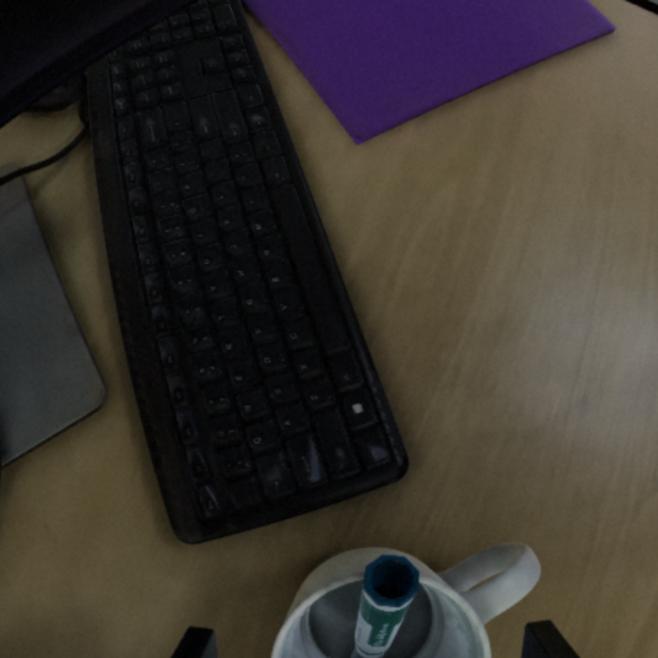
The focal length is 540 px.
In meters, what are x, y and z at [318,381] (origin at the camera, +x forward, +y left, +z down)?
(0.312, 0.006, 0.030)

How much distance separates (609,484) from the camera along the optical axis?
0.308 meters

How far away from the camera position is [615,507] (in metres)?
0.304

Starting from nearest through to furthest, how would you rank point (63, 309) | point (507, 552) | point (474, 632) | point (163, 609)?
point (474, 632) → point (507, 552) → point (163, 609) → point (63, 309)

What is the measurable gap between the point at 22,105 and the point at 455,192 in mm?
281

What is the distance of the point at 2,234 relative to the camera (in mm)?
358

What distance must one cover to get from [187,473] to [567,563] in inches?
9.29

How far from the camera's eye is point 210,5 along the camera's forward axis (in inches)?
15.71

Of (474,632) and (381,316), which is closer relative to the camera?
(474,632)

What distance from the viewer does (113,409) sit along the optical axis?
0.330 m

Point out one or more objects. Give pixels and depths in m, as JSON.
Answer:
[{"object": "black keyboard", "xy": [192, 278], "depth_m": 0.325}, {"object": "marker", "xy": [387, 587], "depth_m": 0.194}, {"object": "purple sheet", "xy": [374, 34], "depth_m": 0.402}]

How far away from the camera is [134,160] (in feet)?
1.145

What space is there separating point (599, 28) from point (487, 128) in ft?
0.586

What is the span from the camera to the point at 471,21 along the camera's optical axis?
40.4 cm

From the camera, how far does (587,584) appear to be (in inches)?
11.48

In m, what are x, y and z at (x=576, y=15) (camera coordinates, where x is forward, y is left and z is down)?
(0.406, -0.229, -0.286)

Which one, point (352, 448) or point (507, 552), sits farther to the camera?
point (352, 448)

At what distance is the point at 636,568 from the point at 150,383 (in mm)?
329
